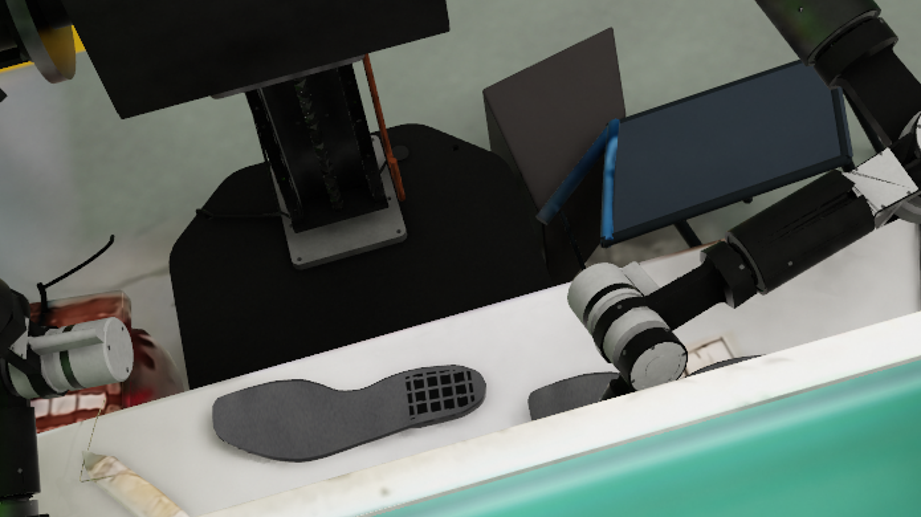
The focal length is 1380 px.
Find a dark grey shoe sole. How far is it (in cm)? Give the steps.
Position in the image: (398, 407)
Endpoints: (213, 428), (482, 403)
Span in the image = √((482 - 213)² + (428 - 403)²) = 270 px
Physical span ≈ 26.5 cm
Depth = focal length × physical span / span in the image = 1380 × 26.5 / 270 = 135.4 cm
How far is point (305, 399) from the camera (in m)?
1.383
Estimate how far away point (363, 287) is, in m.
1.963
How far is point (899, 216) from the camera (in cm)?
131.0
